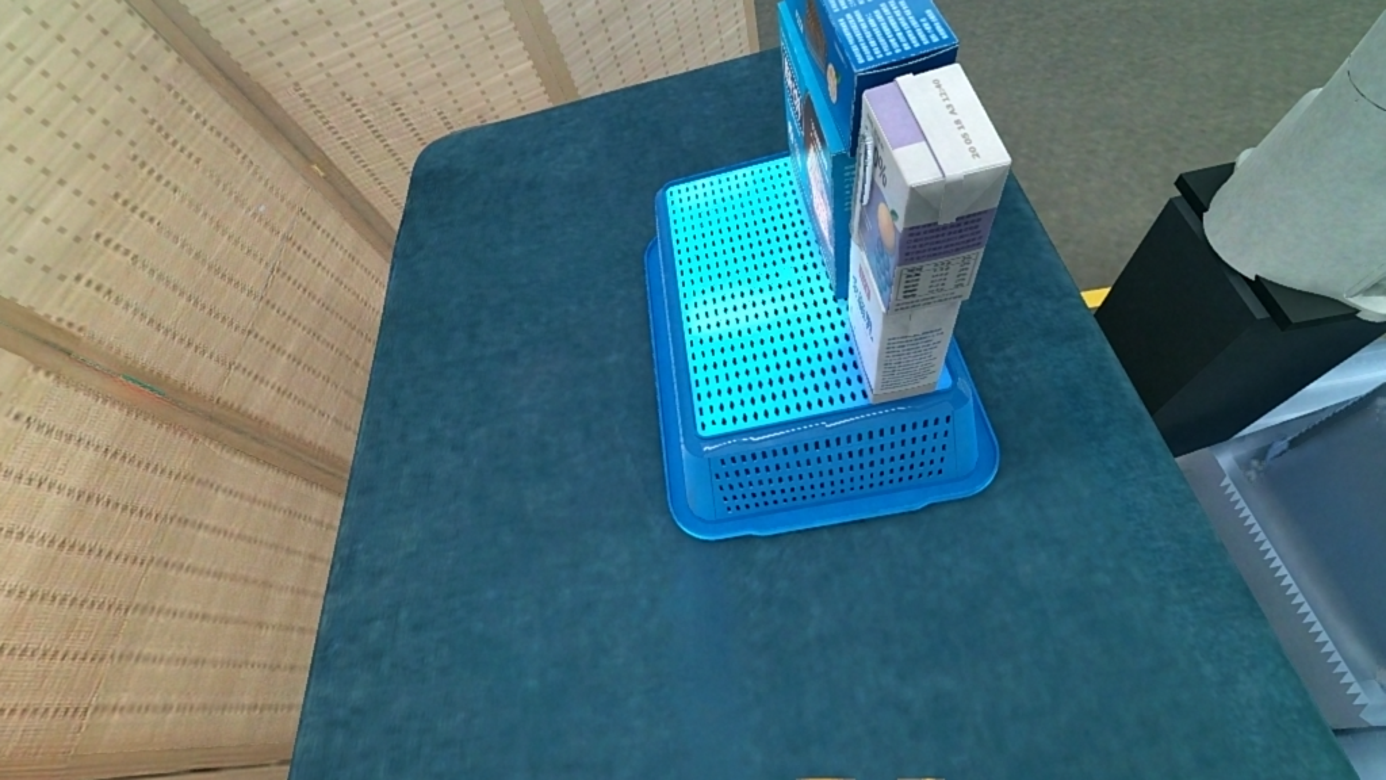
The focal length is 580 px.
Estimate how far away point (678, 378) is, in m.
0.437
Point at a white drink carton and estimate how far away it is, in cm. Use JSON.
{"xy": [895, 356], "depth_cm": 33.3}
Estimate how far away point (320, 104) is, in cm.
105.1
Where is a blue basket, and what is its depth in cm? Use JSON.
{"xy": [963, 404], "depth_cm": 38.3}
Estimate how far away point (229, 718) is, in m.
0.965
